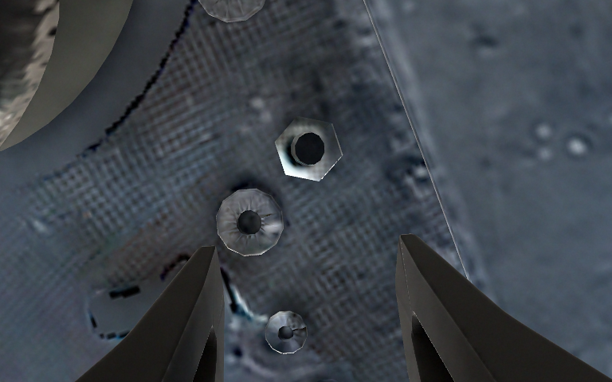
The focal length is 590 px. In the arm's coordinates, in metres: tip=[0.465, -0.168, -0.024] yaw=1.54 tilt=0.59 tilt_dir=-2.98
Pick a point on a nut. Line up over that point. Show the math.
Nut: pixel (311, 126)
Spot straight below the gripper: (326, 227)
Error right in the image: about -0.002 m
Error up in the image: about 0.028 m
Image right, in the arm's axes = (cos(yaw), sin(yaw)) = (cos(1.54), sin(1.54)) = (0.031, 1.000)
Image up, in the arm's axes = (-sin(yaw), cos(yaw)) = (-1.000, 0.031)
Move = error right * image right + error up * image up = -0.002 * (0.031, 1.000) + 0.028 * (-1.000, 0.031) = (-0.028, -0.001) m
Target = tip + move = (0.465, -0.168) + (-0.028, -0.001) = (0.437, -0.169) m
Length of the move = sqrt((-0.028)^2 + (-0.001)^2) = 0.028 m
Lined up before moving (within 0.02 m)? 0.028 >= 0.02, so no
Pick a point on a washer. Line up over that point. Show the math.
Washer: pixel (230, 216)
Spot straight below the gripper: (326, 227)
Error right in the image: about -0.026 m
Error up in the image: about 0.005 m
Image right, in the arm's axes = (cos(yaw), sin(yaw)) = (cos(1.54), sin(1.54)) = (0.031, 1.000)
Image up, in the arm's axes = (-sin(yaw), cos(yaw)) = (-1.000, 0.031)
Move = error right * image right + error up * image up = -0.026 * (0.031, 1.000) + 0.005 * (-1.000, 0.031) = (-0.006, -0.026) m
Target = tip + move = (0.465, -0.168) + (-0.006, -0.026) = (0.459, -0.194) m
Length of the move = sqrt((-0.006)^2 + (-0.026)^2) = 0.027 m
Lined up before moving (within 0.02 m)? 0.027 >= 0.02, so no
